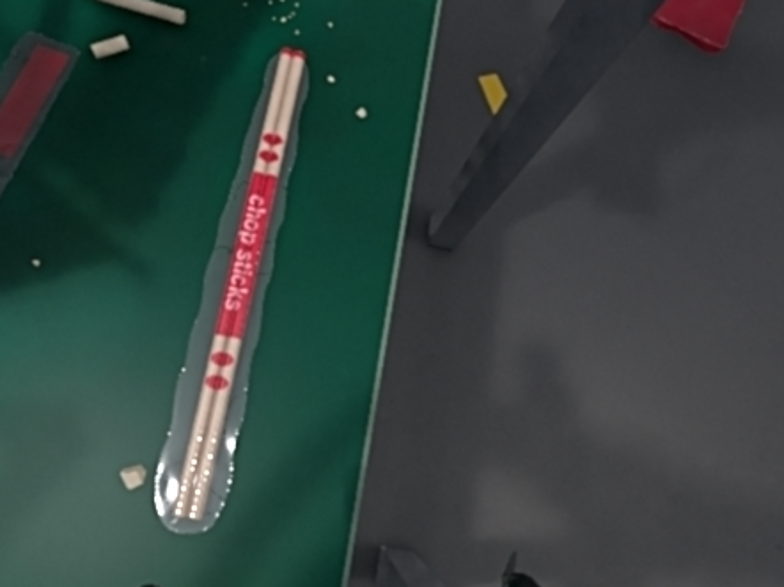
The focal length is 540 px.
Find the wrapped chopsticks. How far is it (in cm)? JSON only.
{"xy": [236, 321], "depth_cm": 18.7}
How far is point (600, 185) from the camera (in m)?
1.058
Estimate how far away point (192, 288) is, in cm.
19.2
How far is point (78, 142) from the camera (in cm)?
19.9
